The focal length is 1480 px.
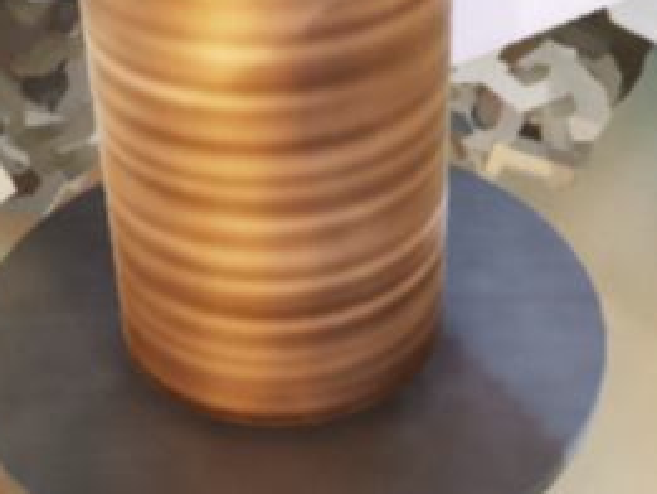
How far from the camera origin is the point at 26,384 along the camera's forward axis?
12.2 cm

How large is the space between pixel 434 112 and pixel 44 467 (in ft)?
0.13

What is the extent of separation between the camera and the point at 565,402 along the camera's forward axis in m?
0.12

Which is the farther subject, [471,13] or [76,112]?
[76,112]

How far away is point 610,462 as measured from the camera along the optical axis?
0.14m

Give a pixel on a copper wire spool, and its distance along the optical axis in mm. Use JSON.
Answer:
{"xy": [205, 301], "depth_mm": 111}

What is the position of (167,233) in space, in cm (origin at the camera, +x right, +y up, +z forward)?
(-1.2, 0.1, 10.8)

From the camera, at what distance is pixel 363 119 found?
102mm

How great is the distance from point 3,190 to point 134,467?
0.04 meters

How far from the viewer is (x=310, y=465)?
11.5cm

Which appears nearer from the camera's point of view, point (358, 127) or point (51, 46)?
point (358, 127)

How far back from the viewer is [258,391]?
11.5 centimetres

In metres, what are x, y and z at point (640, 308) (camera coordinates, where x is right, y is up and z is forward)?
(0.030, -0.006, 0.145)

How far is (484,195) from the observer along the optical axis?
14.1 cm

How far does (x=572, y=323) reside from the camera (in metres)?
0.13

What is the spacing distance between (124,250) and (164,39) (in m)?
0.02

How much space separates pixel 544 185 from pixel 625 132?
1.1cm

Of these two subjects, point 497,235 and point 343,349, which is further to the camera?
point 497,235
